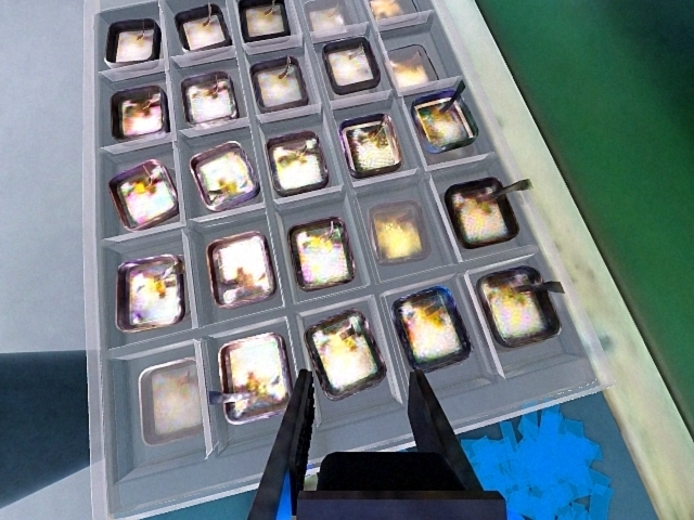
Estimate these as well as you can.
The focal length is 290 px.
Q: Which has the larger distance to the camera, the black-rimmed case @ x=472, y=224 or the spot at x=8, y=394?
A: The spot at x=8, y=394 sits farther back.
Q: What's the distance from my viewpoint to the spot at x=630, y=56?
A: It's 10.2 inches away.
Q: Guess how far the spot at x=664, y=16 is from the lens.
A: About 10.6 inches.
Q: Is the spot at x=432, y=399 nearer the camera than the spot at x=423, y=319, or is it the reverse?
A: Going with the spot at x=432, y=399.
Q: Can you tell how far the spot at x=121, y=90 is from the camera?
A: Roughly 8.8 inches from the viewpoint.
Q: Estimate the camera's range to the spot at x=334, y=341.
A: The camera is 7.1 inches from the spot at x=334, y=341.
